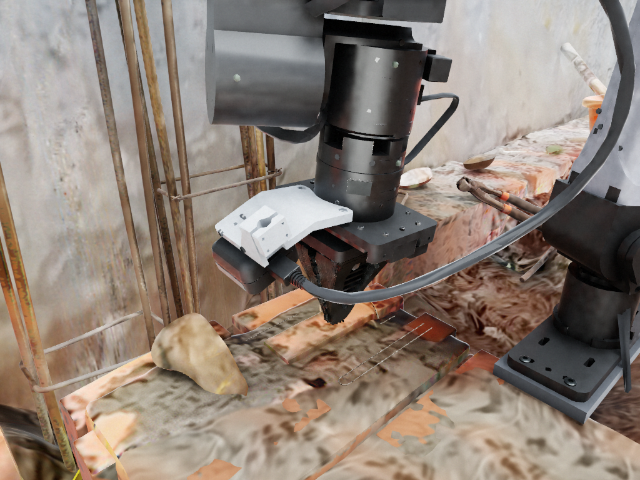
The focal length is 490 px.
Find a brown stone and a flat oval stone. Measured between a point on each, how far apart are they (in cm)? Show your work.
Brown stone: pixel (187, 354), depth ≈ 41.6 cm
Flat oval stone: pixel (484, 161), depth ≈ 92.5 cm
Gap in the image plane ≈ 49.3 cm
Depth gap = 92.5 - 41.6 = 50.9 cm
Total distance = sqrt(gap in the image plane^2 + depth gap^2) = sqrt(49.3^2 + 50.9^2) = 70.9 cm
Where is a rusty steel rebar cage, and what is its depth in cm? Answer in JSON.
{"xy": [273, 174], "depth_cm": 58.1}
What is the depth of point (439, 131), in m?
0.96
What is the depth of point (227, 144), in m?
0.64
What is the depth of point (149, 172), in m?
0.47
